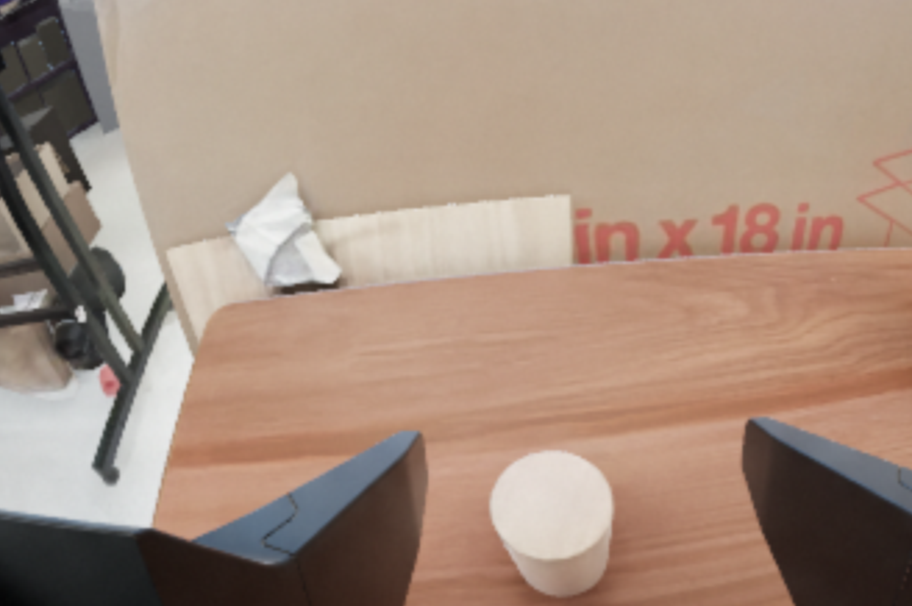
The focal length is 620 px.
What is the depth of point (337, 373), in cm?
25.9
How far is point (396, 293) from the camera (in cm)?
29.1
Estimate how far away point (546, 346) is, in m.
0.268
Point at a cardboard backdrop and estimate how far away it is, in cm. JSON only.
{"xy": [838, 115], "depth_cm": 28.4}
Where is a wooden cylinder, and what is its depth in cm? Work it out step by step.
Pixel: (540, 501)
Opposite edges: (509, 550), (611, 491)
Span in pixels = √((611 - 509)² + (550 - 491)²) = 118 px
Actual span ≈ 3.0 cm
Depth = focal length × actual span / span in pixels = 620 × 3.0 / 118 = 15.8 cm
